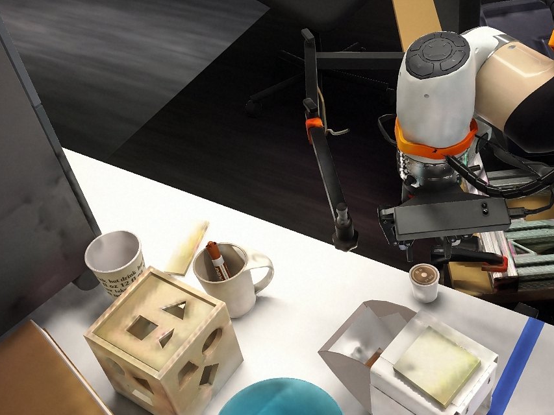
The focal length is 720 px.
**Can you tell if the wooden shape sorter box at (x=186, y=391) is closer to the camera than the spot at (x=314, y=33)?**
yes

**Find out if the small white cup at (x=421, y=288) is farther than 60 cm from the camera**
yes

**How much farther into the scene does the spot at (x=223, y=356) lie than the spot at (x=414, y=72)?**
around 25.7 cm

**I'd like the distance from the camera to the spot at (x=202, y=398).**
around 102.1 cm

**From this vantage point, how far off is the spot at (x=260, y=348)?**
around 110.0 cm

